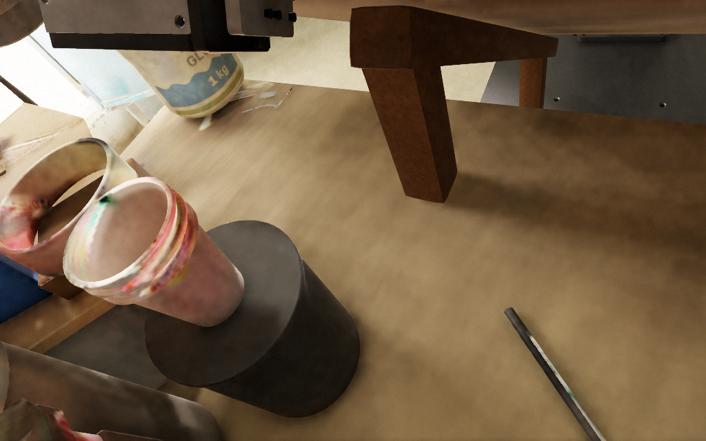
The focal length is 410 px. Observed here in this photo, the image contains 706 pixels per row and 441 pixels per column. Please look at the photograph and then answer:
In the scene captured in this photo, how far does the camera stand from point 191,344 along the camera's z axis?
0.195 meters

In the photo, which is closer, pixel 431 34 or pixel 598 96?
pixel 431 34

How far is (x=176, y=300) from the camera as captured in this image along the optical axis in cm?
16.5

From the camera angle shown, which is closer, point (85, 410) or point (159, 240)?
point (159, 240)

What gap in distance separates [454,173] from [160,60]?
31.5 centimetres

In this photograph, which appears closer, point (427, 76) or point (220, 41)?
point (220, 41)

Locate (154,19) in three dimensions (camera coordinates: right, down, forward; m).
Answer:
(-0.074, -0.075, 0.153)

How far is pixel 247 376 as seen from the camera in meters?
0.188

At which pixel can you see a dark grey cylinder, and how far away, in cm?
(302,353), 20.7 cm

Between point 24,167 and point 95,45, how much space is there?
8.58 inches

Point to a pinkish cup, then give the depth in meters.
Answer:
(156,255), 0.146 meters

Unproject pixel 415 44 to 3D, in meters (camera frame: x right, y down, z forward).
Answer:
(0.032, -0.090, 0.210)

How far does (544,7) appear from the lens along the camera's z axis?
266mm

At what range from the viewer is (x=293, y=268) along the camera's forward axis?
7.90 inches

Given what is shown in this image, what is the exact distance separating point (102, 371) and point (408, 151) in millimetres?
247

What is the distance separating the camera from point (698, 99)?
0.780 m

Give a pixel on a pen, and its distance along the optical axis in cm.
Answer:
(517, 322), 24.9 cm

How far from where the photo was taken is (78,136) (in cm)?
32.2

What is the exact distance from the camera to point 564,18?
36.2 centimetres

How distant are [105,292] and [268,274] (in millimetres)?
73
